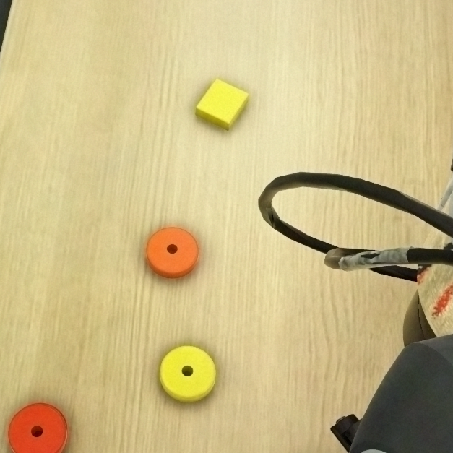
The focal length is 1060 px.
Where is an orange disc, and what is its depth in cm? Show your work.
Pixel: (170, 266)
Edges: (146, 252), (198, 252)
Size in the image = 198 - 146 = 52 px
Actual size: about 3.6 cm
Distance = focal length * actual size / size in the image = 1060 * 3.6 / 52 = 73.4 cm
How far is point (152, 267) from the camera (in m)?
0.741
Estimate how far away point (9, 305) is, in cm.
73.6
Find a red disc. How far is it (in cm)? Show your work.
Pixel: (20, 438)
Edges: (8, 428), (66, 428)
Size in the image = 66 - 8 = 58 px
Actual size: about 3.6 cm
Distance = focal length * actual size / size in the image = 1060 * 3.6 / 58 = 65.8 cm
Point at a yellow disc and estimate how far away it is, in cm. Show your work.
Pixel: (190, 387)
Edges: (159, 374), (215, 374)
Size in the image = 215 - 159 = 56 px
Actual size: about 3.7 cm
Distance = focal length * actual size / size in the image = 1060 * 3.7 / 56 = 70.0 cm
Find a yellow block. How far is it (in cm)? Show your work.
Pixel: (217, 102)
Edges: (212, 123), (231, 85)
Size in the image = sqrt((231 - 212)^2 + (123 - 85)^2) = 42 px
Actual size: about 3.3 cm
Distance = focal length * actual size / size in the image = 1060 * 3.3 / 42 = 83.3 cm
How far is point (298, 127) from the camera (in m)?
0.805
